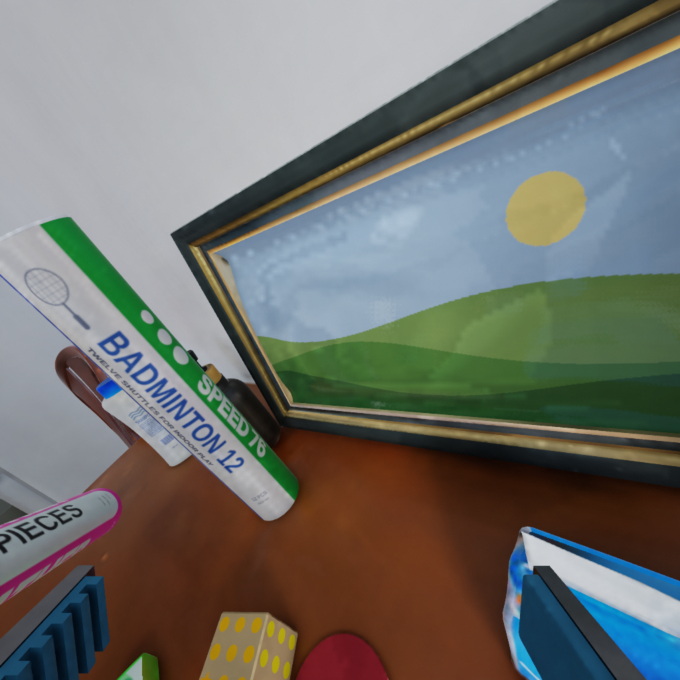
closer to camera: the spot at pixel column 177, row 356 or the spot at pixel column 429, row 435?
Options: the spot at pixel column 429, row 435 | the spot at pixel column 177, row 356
the spot at pixel column 177, row 356
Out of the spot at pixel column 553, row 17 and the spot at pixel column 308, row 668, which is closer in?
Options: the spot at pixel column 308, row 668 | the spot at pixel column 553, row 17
the spot at pixel column 553, row 17
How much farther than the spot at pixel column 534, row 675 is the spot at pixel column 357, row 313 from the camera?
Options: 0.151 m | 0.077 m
0.151 m
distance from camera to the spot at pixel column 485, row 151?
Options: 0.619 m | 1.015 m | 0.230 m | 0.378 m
0.230 m
